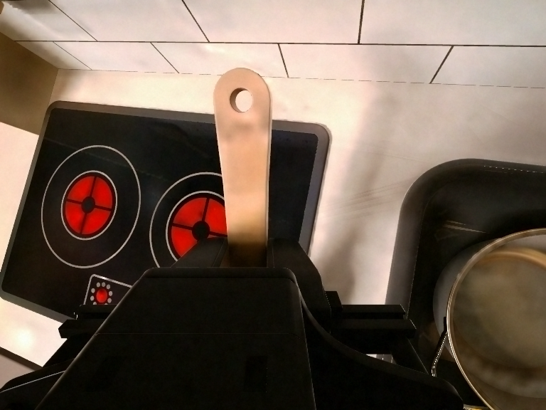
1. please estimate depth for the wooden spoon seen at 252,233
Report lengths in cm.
~10.1 cm
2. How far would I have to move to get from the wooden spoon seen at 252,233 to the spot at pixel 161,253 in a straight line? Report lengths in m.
~0.130 m
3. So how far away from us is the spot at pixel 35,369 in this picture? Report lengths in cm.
~36.8 cm
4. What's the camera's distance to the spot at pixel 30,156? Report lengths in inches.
~10.1 in
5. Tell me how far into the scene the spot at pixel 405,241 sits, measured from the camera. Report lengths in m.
~0.159 m
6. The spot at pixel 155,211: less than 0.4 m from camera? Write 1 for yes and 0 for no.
1
